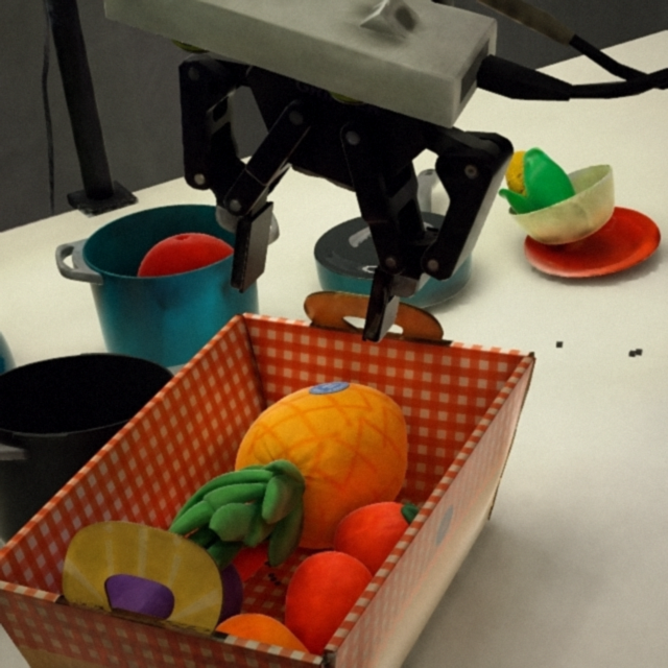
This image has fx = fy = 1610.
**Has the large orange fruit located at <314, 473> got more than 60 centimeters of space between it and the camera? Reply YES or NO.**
YES

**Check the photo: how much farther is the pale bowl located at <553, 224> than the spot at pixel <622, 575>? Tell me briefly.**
Estimated 29.7 centimeters.

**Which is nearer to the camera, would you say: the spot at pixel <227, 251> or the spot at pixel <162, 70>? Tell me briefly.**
The spot at pixel <227, 251>.

